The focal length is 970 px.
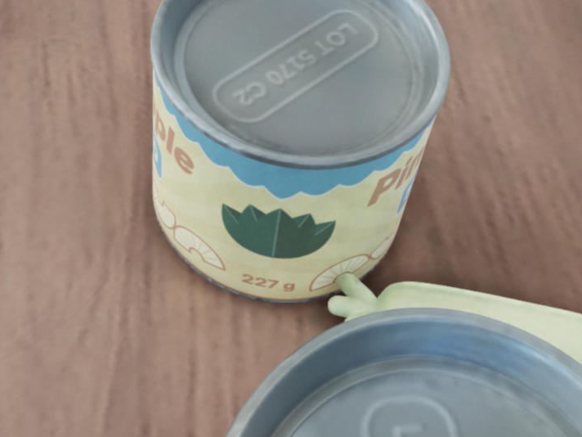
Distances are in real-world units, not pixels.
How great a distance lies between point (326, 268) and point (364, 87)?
44 mm

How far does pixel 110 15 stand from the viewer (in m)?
0.289

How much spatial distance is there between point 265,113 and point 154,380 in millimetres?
67

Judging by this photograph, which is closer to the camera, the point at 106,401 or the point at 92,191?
the point at 106,401

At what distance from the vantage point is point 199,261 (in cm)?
23.6

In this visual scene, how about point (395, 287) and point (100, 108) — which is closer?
point (395, 287)

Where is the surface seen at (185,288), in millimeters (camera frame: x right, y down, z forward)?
(-26, 17, 238)

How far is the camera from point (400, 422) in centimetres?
14.1

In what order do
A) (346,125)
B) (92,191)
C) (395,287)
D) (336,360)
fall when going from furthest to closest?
(92,191)
(395,287)
(346,125)
(336,360)

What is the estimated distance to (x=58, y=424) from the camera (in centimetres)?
21.5

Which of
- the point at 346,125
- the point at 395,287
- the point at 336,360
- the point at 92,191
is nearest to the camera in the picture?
the point at 336,360

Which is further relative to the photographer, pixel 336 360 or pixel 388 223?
pixel 388 223

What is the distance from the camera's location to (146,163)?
0.850 feet

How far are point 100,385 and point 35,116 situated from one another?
8.4 cm

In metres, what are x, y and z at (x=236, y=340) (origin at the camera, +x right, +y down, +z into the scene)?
(-0.013, 0.029, 0.231)

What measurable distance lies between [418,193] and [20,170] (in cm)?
10.6

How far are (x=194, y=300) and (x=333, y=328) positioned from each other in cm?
10.0

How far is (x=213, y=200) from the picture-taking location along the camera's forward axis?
0.212 m

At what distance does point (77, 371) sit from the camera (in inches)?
8.76

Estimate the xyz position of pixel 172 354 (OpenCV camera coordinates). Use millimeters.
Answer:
(-28, 32, 227)

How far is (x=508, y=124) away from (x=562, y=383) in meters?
0.148

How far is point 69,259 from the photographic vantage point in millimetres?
239

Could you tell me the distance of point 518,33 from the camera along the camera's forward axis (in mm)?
302
